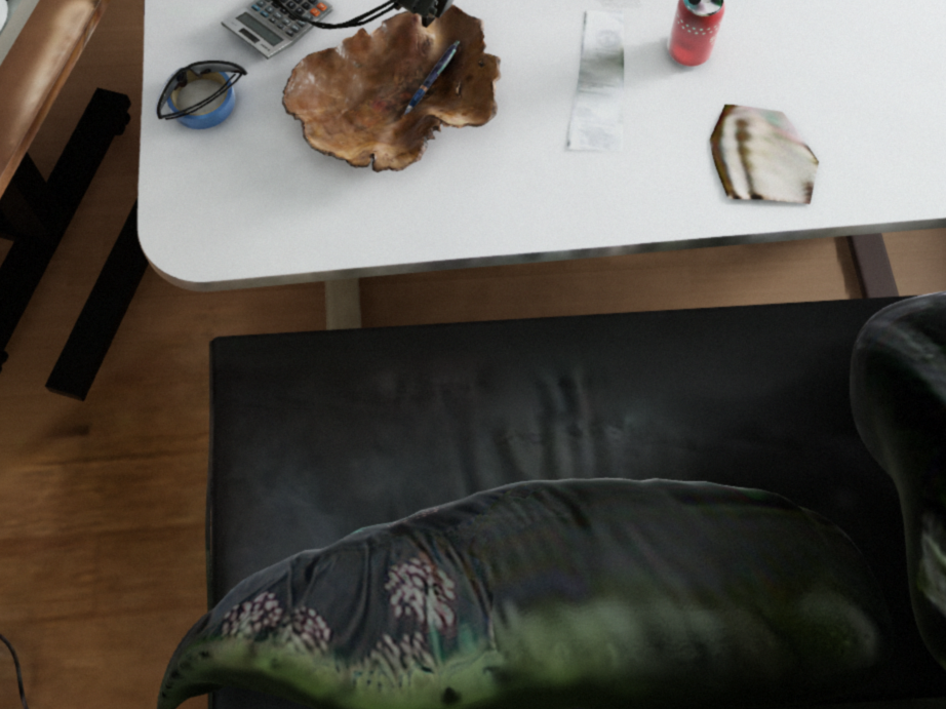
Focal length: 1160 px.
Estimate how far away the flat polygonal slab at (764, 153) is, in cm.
160.6
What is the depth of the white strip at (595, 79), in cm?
169.0
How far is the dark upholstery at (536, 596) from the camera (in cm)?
138.6
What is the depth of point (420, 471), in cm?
161.9
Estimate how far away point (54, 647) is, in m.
2.002
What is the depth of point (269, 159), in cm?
162.5
